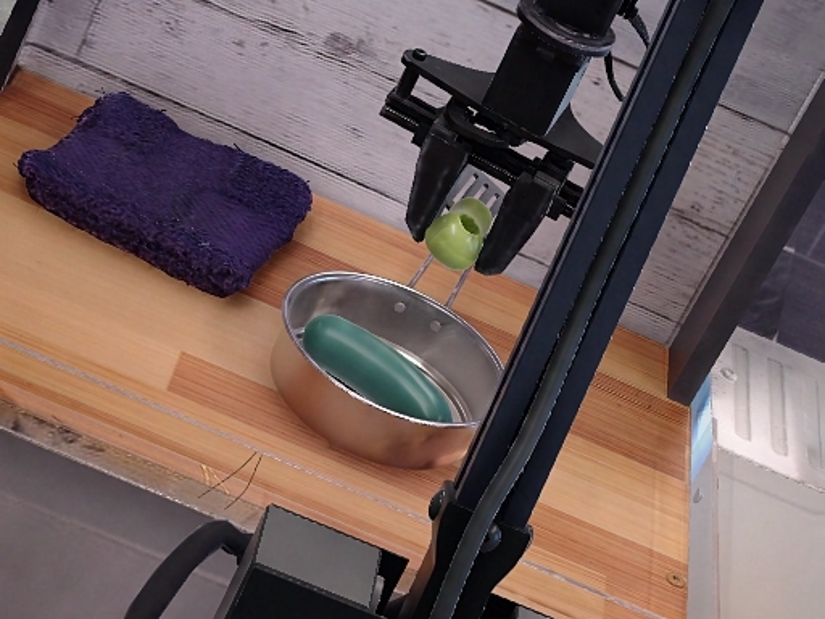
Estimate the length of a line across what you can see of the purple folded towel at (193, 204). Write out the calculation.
Actual size: about 10.4 cm
Opposite edges: (60, 138), (280, 248)
Apparent size = sqrt((280 - 60)^2 + (248 - 138)^2) = 246 px
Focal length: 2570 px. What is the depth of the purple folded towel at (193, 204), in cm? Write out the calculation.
Depth = focal length * actual size / apparent size = 2570 * 10.4 / 246 = 108.7 cm
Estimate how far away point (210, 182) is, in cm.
111.0
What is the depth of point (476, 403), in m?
1.056
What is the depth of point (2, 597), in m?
1.013
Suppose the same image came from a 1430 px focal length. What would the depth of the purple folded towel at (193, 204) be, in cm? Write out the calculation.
Depth = focal length * actual size / apparent size = 1430 * 10.4 / 246 = 60.5 cm
